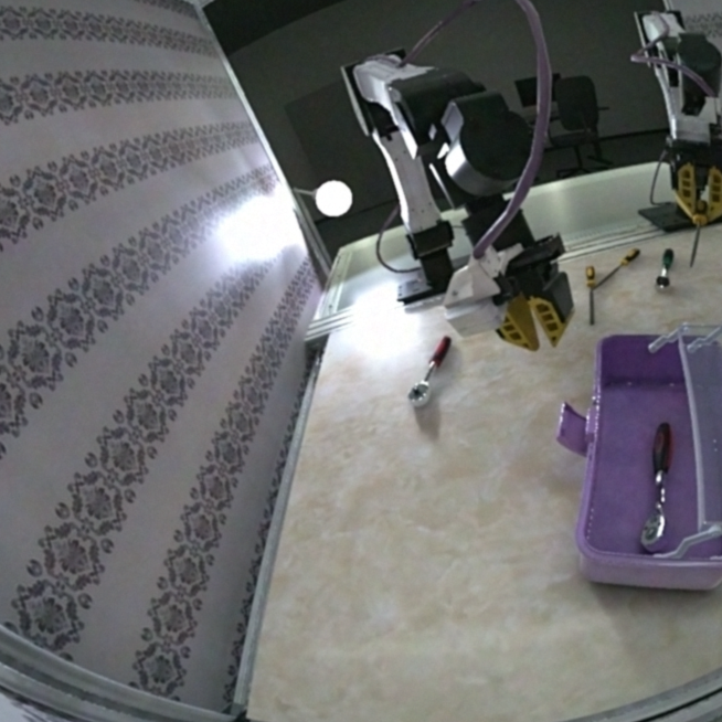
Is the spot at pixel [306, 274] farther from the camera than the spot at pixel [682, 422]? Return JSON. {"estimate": true}
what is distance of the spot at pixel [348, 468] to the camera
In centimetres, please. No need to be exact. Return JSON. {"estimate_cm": 49}
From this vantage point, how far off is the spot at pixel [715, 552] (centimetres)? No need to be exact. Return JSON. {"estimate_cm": 21}
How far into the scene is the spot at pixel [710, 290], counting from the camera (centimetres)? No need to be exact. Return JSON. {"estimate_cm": 44}
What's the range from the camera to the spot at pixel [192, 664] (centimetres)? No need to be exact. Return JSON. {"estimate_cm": 30}
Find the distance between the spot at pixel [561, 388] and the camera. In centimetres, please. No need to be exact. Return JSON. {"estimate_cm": 44}
